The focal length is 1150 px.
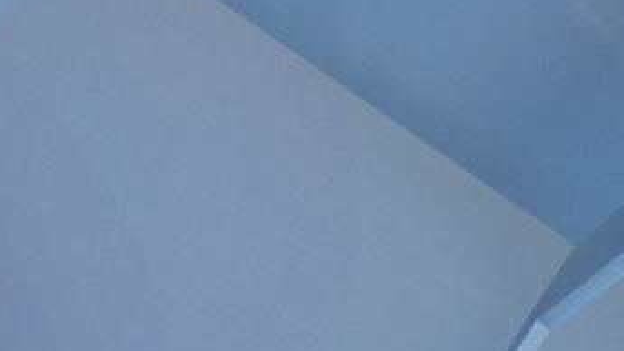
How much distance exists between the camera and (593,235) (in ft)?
4.111

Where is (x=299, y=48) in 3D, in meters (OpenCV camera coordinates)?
(-0.015, -0.151, 1.362)

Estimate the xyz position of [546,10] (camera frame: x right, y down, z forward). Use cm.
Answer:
(20.7, -14.8, 104.7)

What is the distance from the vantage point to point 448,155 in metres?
1.351

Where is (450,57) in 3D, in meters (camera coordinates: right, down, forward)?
(0.140, -0.121, 1.193)

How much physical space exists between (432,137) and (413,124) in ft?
0.082

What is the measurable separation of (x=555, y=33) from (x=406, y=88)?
25.4 centimetres

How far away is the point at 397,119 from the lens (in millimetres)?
1355

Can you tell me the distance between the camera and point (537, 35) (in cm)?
108.3

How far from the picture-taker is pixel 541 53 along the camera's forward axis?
1.101 m

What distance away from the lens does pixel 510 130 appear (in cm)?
123.3

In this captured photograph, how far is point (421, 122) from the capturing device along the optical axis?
1.330 metres

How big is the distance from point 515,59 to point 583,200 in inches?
8.19

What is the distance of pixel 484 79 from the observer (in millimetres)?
1187

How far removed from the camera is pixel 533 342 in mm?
1226
